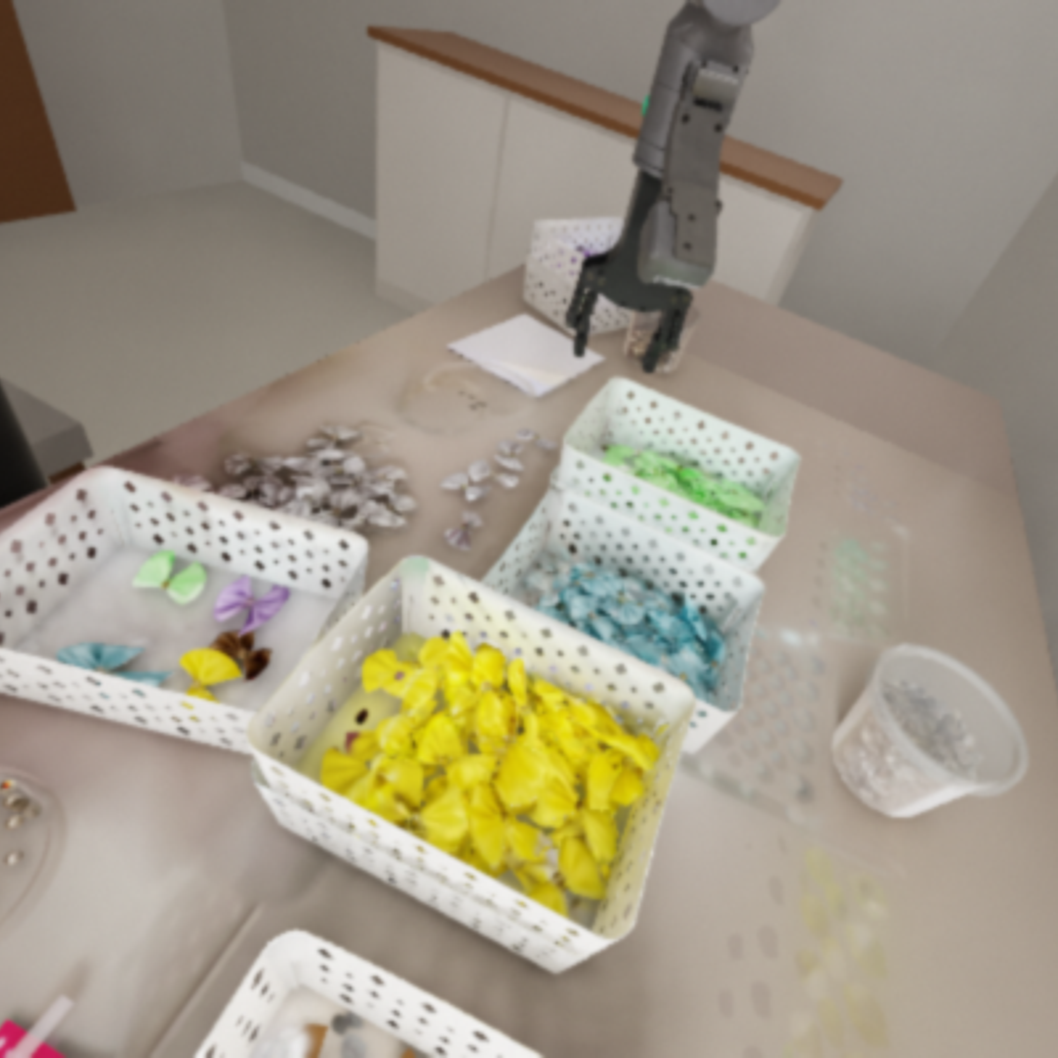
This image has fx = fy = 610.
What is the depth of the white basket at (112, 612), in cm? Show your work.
Physical size ≈ 14.7 cm
Edge pixels: (105, 717), (164, 481)
Size in the image = √((164 - 105)² + (717 - 481)²) = 243 px
Depth = focal length × physical size / size in the image = 610 × 14.7 / 243 = 36.9 cm
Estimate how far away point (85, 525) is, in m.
0.388
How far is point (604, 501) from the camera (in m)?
0.480
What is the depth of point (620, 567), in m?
0.499
